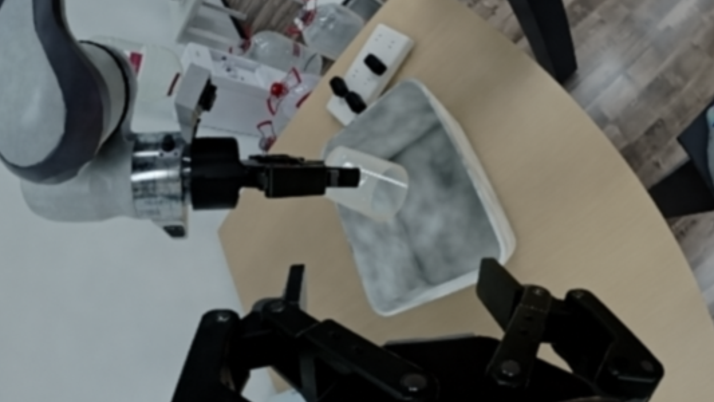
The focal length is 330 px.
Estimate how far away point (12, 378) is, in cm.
45.7
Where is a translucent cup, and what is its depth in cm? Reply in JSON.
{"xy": [374, 203], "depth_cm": 36.2}
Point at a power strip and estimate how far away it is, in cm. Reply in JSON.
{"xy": [370, 64], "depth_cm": 58.9}
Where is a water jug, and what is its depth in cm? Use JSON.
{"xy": [342, 28], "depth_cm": 124.2}
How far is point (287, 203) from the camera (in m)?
0.861
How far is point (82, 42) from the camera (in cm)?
17.9
